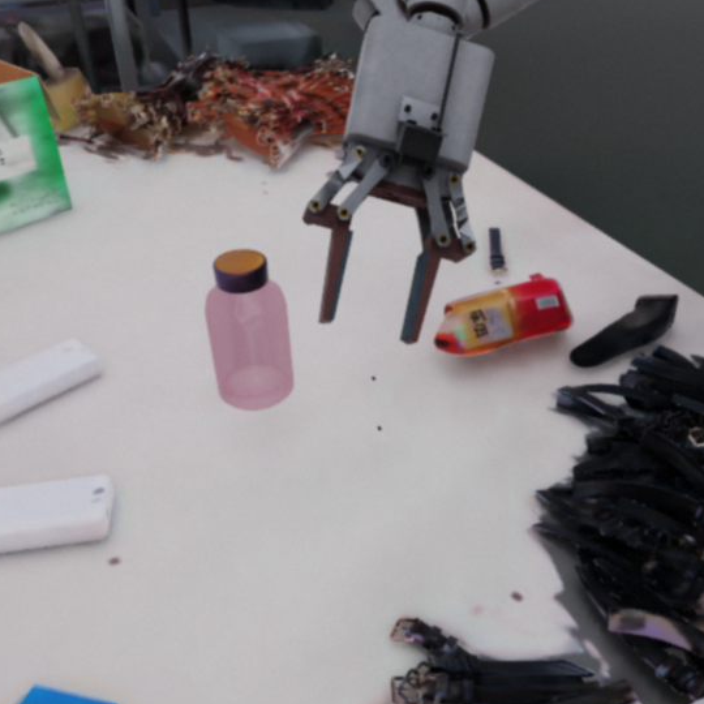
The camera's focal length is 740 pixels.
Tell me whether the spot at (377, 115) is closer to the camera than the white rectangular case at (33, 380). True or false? True.
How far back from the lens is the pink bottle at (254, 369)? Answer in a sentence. The pink bottle at (254, 369) sits 86.8 centimetres from the camera.
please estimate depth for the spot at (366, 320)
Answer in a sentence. The spot at (366, 320) has a depth from the camera of 107.3 centimetres.
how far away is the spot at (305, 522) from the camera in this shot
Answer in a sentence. The range from the camera to the spot at (305, 522) is 76.1 centimetres.
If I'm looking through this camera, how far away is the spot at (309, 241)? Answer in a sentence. The depth of the spot at (309, 241) is 128.2 centimetres.
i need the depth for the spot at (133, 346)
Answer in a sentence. The camera sees the spot at (133, 346) at a depth of 103.5 centimetres.
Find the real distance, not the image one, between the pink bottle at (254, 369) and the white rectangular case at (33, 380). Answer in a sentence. The Euclidean distance from the pink bottle at (254, 369) to the white rectangular case at (33, 380) measures 29.2 centimetres.
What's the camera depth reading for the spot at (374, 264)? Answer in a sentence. The spot at (374, 264) appears at a camera distance of 121.0 centimetres.
